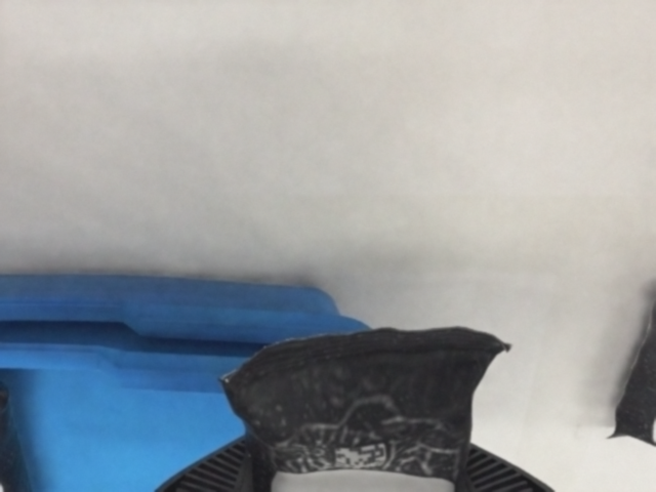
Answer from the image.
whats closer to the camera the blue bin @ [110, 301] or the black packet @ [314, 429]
the black packet
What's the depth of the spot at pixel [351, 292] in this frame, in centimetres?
34.7 centimetres
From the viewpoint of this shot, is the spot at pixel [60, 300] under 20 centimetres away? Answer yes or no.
no
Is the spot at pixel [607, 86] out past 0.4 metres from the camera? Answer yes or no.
no
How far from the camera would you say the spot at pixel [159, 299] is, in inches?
11.8 inches
